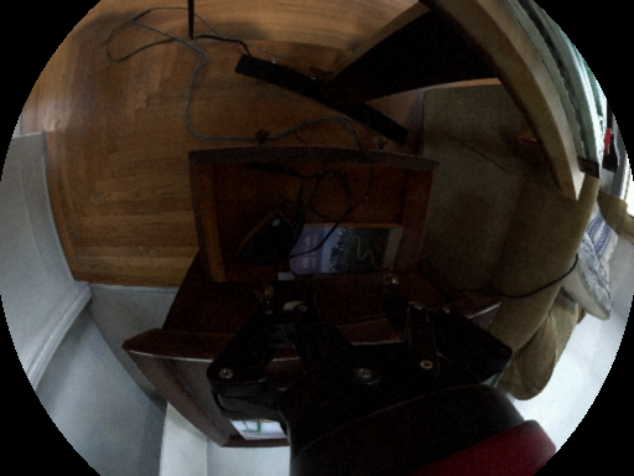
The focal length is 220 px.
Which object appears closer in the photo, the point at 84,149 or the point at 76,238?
the point at 84,149

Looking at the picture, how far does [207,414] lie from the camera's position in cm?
26.7

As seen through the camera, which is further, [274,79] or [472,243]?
[472,243]

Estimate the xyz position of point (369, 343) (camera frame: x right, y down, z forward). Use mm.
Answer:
(24, 49, 93)

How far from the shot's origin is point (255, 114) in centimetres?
66.6

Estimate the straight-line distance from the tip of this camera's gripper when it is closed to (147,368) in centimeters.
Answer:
24.5

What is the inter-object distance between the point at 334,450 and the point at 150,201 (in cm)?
95.8

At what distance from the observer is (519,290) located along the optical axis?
358 mm

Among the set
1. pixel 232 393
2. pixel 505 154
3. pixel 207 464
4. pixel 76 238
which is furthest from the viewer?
pixel 76 238

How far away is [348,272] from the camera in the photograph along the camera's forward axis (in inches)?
17.73

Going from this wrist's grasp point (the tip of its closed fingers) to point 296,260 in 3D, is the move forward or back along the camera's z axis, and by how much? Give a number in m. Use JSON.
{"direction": "forward", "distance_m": 0.234}

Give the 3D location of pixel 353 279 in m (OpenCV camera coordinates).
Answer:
(0.059, 0.067, 0.352)

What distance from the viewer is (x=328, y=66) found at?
0.63m

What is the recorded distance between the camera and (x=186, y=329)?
0.714 ft

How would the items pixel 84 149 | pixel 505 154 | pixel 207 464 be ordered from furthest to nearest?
pixel 84 149 > pixel 505 154 > pixel 207 464

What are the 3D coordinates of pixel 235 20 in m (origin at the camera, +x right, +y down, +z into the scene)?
(-0.289, -0.775, 0.478)

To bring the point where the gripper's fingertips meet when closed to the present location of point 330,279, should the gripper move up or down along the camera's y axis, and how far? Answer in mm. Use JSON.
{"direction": "down", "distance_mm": 23}

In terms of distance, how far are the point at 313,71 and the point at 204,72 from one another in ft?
1.27

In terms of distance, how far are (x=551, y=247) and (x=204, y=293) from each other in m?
0.67

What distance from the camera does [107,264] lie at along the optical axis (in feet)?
2.43

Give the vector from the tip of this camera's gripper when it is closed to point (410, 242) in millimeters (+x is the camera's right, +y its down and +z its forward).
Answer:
(153, -35, 225)

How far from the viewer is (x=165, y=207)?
0.72 metres

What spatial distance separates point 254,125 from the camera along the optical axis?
68.2 cm

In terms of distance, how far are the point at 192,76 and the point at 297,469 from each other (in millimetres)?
915

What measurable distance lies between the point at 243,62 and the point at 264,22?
24.7cm

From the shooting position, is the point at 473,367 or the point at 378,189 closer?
the point at 473,367

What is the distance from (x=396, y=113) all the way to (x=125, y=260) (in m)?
1.36
